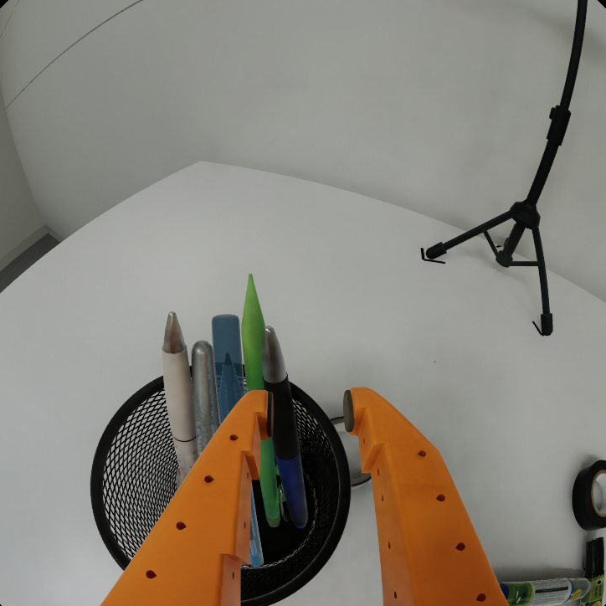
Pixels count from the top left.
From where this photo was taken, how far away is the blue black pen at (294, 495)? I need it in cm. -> ~11.6 cm.
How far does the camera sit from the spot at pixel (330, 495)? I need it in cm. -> ~9.8 cm.
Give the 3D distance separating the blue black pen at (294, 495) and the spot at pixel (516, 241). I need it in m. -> ~0.338 m.
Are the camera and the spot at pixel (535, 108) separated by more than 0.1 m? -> Yes.
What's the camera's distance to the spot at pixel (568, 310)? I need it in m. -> ~0.282 m.
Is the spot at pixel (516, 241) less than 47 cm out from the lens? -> Yes.
